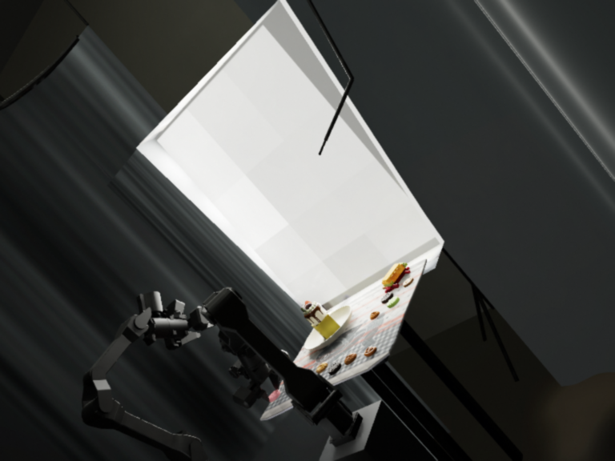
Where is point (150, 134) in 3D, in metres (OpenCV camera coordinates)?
(-0.526, -0.324, 1.974)

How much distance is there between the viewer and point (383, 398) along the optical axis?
2.027 meters

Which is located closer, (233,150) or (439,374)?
(439,374)

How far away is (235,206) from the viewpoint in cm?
213.0

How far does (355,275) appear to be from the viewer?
82.03 inches

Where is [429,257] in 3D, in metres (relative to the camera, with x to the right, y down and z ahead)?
(0.389, 0.086, 1.872)

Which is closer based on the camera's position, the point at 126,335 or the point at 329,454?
the point at 329,454

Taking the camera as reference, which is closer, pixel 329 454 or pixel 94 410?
pixel 329 454

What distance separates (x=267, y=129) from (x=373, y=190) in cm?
40.3

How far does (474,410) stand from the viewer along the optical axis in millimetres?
1910

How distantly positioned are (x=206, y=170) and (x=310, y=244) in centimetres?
45.7

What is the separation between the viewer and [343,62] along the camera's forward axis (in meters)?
1.629

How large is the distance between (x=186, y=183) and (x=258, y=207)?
0.874ft

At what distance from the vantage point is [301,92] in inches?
71.92

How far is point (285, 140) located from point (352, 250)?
0.446 meters

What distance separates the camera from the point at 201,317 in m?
1.669

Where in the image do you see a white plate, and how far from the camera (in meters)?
[315,341], 1.881 meters

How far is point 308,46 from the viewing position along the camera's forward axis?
1749 mm

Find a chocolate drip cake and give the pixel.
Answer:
(312, 311)
